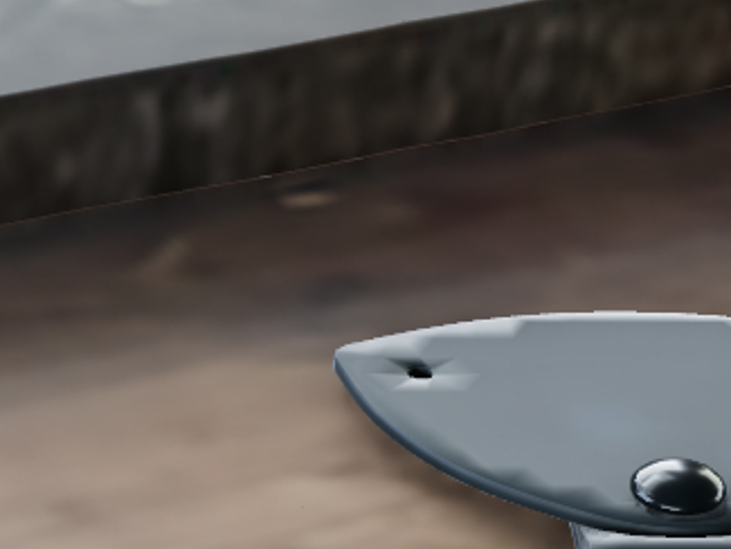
Depth estimate for the surface at (x=417, y=538), please. I need it in inches.

19.6

distance from the surface at (x=133, y=516) to the surface at (x=714, y=187), in inches?

3.0

Report the depth value at the surface at (x=714, y=187). I need it in inches.

21.5

What's the distance from my viewpoint to the surface at (x=682, y=282), in inches?

21.0

How far does the camera sit from the surface at (x=118, y=271), in inches?

20.7

